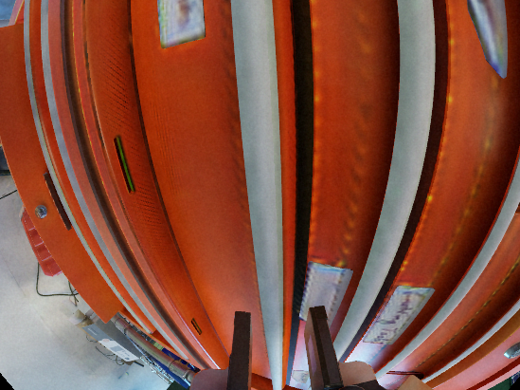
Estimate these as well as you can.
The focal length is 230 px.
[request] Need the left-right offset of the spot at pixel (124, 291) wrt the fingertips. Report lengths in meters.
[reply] 0.214 meters to the left
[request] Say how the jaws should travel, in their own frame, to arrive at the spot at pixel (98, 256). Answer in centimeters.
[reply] 22.2 centimeters to the left, 8.7 centimeters down, 12.7 centimeters forward
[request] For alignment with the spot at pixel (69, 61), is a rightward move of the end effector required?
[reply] nope
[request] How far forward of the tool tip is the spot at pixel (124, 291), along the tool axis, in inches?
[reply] 5.6 inches
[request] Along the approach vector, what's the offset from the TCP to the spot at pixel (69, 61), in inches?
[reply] 1.5 inches
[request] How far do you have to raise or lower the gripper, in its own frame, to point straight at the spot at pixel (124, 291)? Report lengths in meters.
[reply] 0.165 meters down
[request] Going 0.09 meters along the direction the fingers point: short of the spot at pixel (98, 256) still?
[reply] yep
